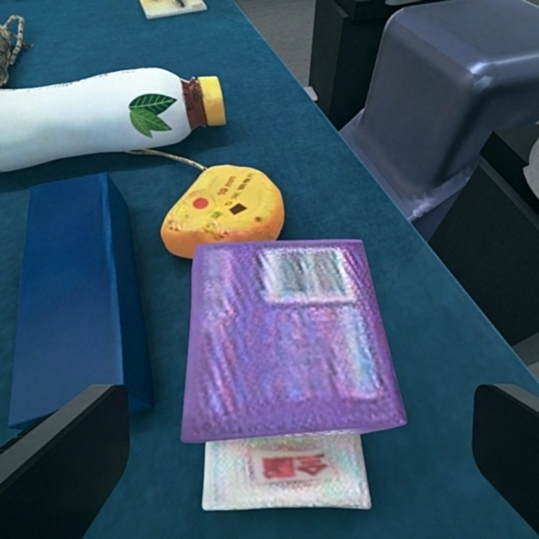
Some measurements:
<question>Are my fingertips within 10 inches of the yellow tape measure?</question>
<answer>yes</answer>
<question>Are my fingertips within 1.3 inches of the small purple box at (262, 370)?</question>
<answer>yes</answer>
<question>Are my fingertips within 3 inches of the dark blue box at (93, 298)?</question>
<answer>no</answer>
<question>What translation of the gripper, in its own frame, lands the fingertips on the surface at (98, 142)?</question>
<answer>left by 6.0 inches, up by 5.2 inches and forward by 7.5 inches</answer>
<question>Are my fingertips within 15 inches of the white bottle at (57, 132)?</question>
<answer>yes</answer>
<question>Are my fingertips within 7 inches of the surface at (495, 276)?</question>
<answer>no</answer>
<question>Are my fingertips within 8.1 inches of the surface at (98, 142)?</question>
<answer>no</answer>
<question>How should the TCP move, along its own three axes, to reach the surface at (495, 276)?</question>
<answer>right by 7.9 inches, up by 0.6 inches and forward by 8.1 inches</answer>
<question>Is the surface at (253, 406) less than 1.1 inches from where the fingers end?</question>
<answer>yes</answer>
